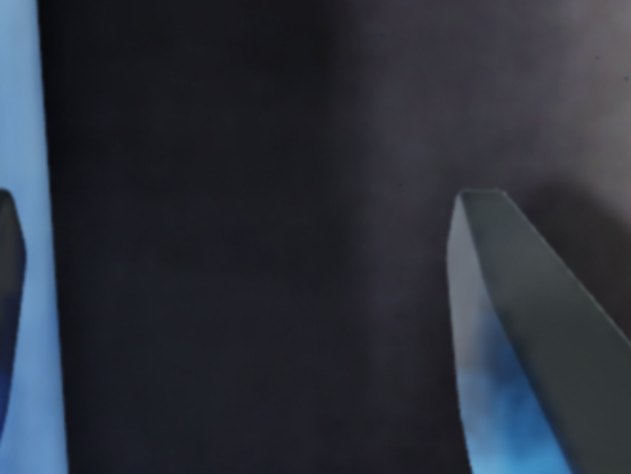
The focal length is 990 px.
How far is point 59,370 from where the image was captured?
0.137m

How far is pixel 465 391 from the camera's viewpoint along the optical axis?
9.3 cm

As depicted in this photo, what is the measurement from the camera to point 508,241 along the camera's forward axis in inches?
3.40

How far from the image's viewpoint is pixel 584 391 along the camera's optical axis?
0.240 ft

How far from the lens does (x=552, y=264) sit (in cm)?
8.4

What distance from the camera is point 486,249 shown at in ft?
0.280

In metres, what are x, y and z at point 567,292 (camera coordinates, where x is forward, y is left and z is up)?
(0.081, -0.020, -0.004)

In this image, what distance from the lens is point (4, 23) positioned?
110 millimetres

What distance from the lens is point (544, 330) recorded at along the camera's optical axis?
7.8 centimetres

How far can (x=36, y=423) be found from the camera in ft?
0.401
